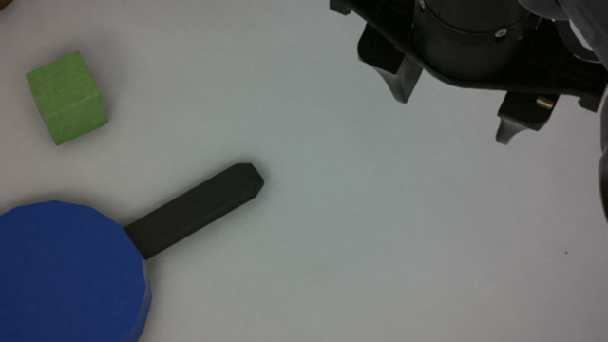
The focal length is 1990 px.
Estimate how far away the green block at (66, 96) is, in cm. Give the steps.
Physical size ≈ 4.6 cm
Edge pixels: (51, 62), (84, 133)
Size in pixels = √((84 - 51)² + (133 - 62)²) = 78 px
Depth = focal length · physical size / size in pixels = 1990 · 4.6 / 78 = 117.4 cm
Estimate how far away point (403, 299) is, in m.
1.110
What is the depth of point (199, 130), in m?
1.170
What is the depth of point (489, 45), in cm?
93.6
